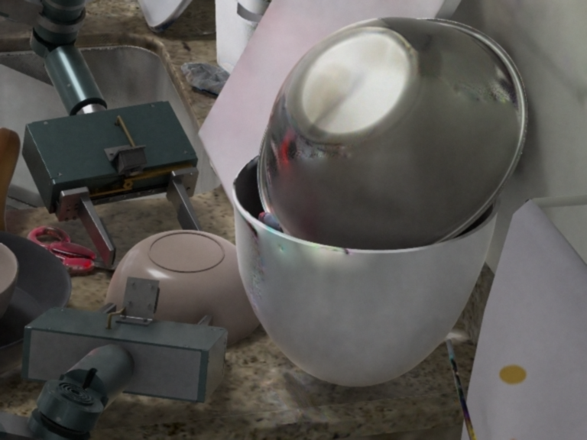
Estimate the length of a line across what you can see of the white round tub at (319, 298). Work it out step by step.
Real size ≈ 19.5 cm
Edges: (237, 260), (469, 297)
Size in the image = √((469 - 237)² + (297 - 260)²) = 235 px
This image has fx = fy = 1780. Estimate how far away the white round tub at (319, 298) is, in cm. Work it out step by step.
Depth = focal length × real size / size in the image = 1780 × 19.5 / 235 = 147.7 cm
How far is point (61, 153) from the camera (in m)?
1.714
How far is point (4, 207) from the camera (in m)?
1.726
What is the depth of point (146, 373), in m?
1.410
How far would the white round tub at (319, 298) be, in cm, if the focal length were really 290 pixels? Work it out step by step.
Depth = focal length × real size / size in the image = 290 × 19.5 / 235 = 24.1 cm
